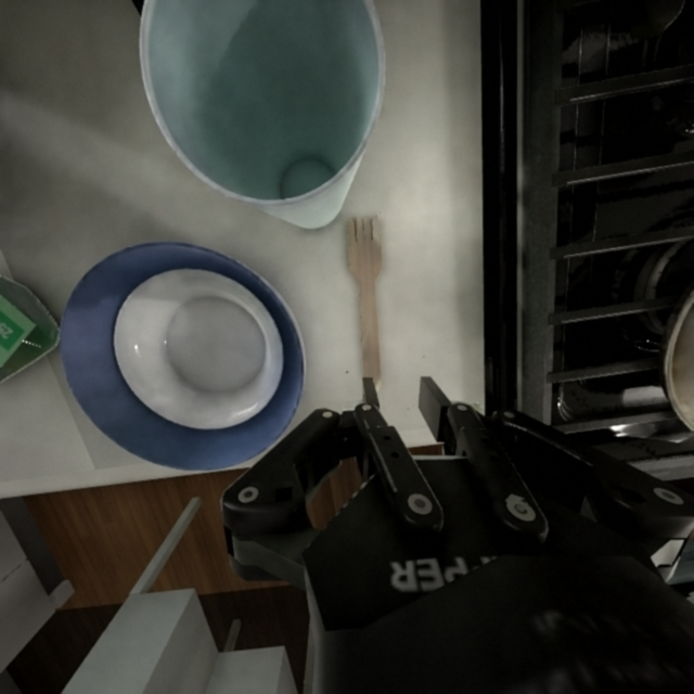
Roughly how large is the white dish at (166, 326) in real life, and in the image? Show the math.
True span ≈ 13.7 cm
Opposite edges: (114, 349), (283, 349)
Span in pixels = 283 - 114 = 169 px
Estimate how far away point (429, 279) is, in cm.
23.6
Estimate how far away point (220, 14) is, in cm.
10.6
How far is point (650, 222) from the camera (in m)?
0.253
